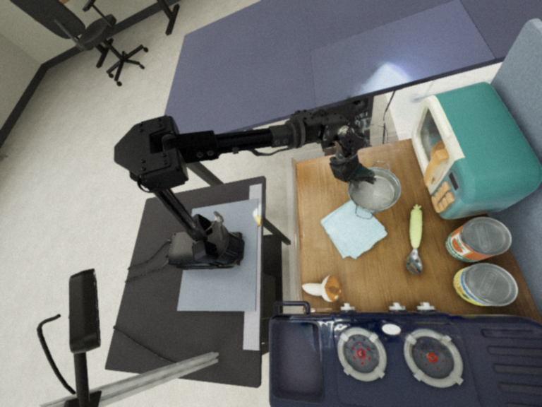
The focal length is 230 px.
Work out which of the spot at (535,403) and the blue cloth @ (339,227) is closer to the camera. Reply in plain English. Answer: I'd say the spot at (535,403).
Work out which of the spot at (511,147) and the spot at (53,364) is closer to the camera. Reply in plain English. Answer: I'd say the spot at (53,364).
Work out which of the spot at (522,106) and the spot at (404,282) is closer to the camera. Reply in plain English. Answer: I'd say the spot at (522,106).
